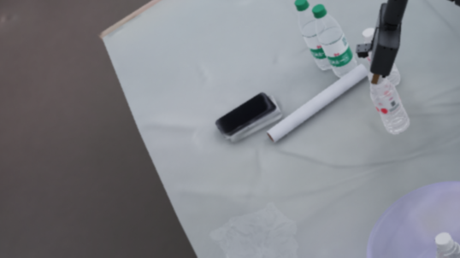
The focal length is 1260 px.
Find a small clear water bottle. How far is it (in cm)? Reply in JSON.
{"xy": [382, 103], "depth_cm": 286.3}
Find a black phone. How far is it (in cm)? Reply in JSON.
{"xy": [235, 123], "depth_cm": 325.7}
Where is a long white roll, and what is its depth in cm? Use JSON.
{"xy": [303, 115], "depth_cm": 318.7}
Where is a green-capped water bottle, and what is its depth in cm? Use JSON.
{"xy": [333, 51], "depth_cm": 320.4}
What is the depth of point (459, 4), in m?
2.621
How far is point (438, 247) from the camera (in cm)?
251.1
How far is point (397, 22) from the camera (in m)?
2.710
